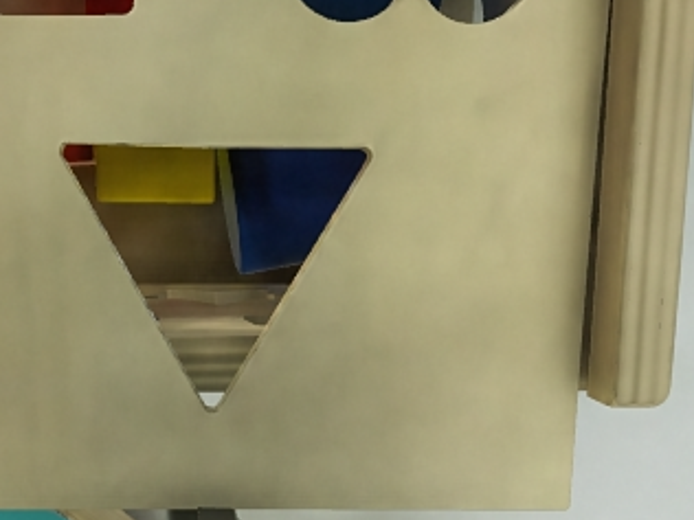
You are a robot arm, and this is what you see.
[request] Is the spot at (501, 102) further back in the scene than the spot at (247, 229)?
[reply] no
[request] distance camera the spot at (60, 292)
Report lengths in cm. Answer in a sentence.
[reply] It's about 16.2 centimeters away.
[request] Estimate the camera's range to the spot at (334, 468). Report lengths in cm. Tell me briefly.
[reply] Approximately 17.1 centimeters.
[request] Estimate the distance between the camera and the spot at (482, 134). Report lengths in cm. Answer in a sentence.
[reply] I'd estimate 17.2 centimeters.
[request] Depth reading at the spot at (280, 174) (cm)? Answer in a sentence.
[reply] It's about 25.6 centimeters away.
